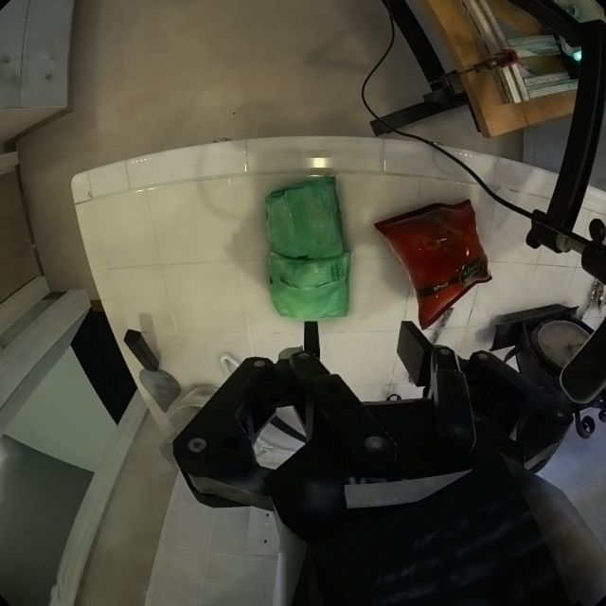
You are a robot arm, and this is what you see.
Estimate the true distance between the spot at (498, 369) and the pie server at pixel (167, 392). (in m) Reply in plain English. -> Close to 0.520 m.
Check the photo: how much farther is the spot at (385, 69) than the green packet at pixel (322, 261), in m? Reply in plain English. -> About 0.552 m further away.
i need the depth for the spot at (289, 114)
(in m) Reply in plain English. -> 1.002 m, roughly.
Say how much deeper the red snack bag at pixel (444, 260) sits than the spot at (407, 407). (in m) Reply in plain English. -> My estimate is 0.182 m.
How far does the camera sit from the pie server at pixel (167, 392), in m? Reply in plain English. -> Depth: 0.477 m.
